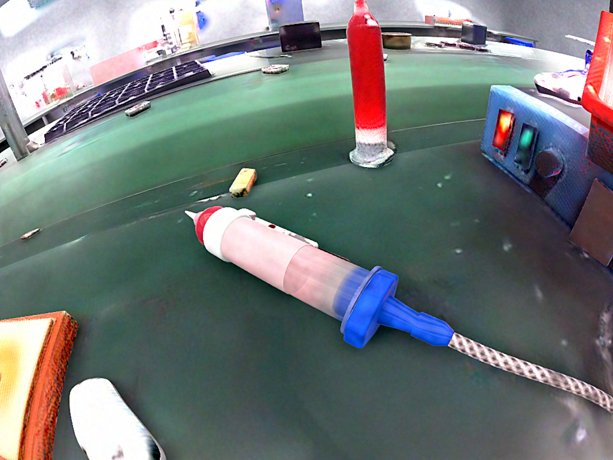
Could you work out the distance between the glue dispenser syringe at (233, 230) and the braided cord at (577, 389)? Answer in meters. Reply in plain English.
In the real scene, the glue dispenser syringe at (233, 230) and the braided cord at (577, 389) are separated by 0.186 m, point to point.
Estimate depth: the braided cord at (577, 389). Answer in meters. Reply in plain English.
The braided cord at (577, 389) appears at a camera distance of 0.078 m.
Which one is farther, camera-wise: the red capped dispenser at (373, 134) or the glue dispenser syringe at (233, 230)? Reply in plain English.
Looking at the red capped dispenser at (373, 134) and the glue dispenser syringe at (233, 230), the one further back is the red capped dispenser.
how far the red capped dispenser at (373, 134) from the black compartment tray at (194, 73)
Answer in meters. Reply in plain English.
The estimated distance from the black compartment tray at (194, 73) to the red capped dispenser at (373, 134) is 0.571 m.
At what distance from the camera does the black compartment tray at (194, 73) appear? Answer in meters. Reply in plain English.
The black compartment tray at (194, 73) sits 0.600 m from the camera.
Q: distance between the surface at (438, 56) and the surface at (60, 197)? Answer in meters. Reply in plain English.
A string stretched from the surface at (438, 56) to the surface at (60, 197) would measure 0.840 m.
how far apart the surface at (270, 224) and the surface at (102, 154)
Answer in meters. Reply in plain English.
As the crow flies, the surface at (270, 224) to the surface at (102, 154) is 0.368 m.
